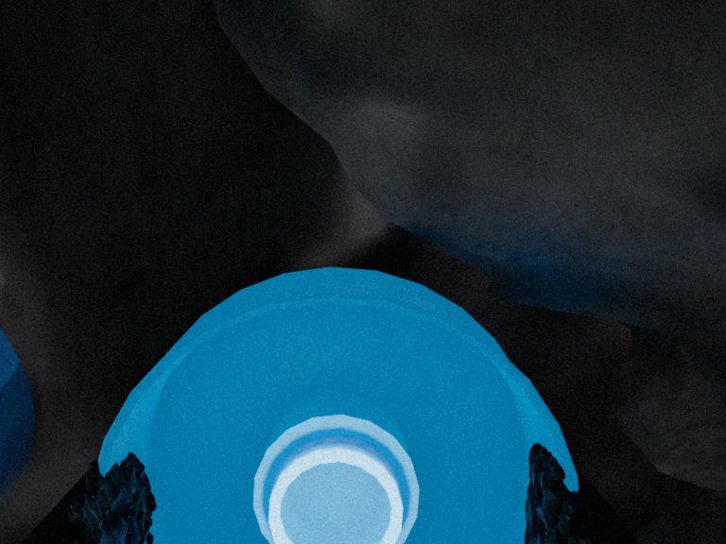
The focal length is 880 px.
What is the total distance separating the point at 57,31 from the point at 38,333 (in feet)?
0.160

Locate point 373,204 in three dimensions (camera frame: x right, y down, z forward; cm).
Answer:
(0.1, -0.8, 10.0)

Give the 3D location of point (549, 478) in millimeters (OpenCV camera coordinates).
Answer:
(22, 24, 103)

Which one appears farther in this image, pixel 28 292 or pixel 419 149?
pixel 28 292

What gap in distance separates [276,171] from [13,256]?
0.044 meters

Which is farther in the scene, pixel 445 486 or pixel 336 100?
pixel 445 486

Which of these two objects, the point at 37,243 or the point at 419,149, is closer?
the point at 419,149

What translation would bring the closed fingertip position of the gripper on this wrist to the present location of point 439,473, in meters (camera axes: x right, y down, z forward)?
(0.014, 0.001, 0.010)

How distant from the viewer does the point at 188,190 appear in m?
0.120

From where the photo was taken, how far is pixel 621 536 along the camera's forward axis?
92 millimetres

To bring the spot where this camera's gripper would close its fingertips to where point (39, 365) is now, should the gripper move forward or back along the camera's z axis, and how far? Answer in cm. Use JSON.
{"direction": "forward", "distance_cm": 2.4}

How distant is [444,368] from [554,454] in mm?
23

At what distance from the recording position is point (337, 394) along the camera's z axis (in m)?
0.122

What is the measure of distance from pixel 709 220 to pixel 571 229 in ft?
0.051

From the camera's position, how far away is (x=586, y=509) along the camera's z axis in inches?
3.83

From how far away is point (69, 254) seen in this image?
0.128 meters

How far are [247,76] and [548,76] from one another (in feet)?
0.182

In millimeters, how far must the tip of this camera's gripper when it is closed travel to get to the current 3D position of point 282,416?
13

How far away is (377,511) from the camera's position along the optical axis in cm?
11.6

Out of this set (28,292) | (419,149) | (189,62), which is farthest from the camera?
(28,292)

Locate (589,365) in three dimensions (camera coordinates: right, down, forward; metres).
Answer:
(0.032, 0.013, 0.124)

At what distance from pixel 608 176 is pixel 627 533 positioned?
0.138 ft

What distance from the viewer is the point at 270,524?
0.350ft

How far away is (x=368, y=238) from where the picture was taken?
0.391 feet

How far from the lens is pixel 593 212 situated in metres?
0.076

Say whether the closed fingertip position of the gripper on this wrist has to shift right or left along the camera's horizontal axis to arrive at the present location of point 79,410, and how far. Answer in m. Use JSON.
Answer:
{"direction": "left", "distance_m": 0.042}

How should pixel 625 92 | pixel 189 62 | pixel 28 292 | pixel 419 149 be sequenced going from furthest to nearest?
pixel 28 292, pixel 189 62, pixel 419 149, pixel 625 92
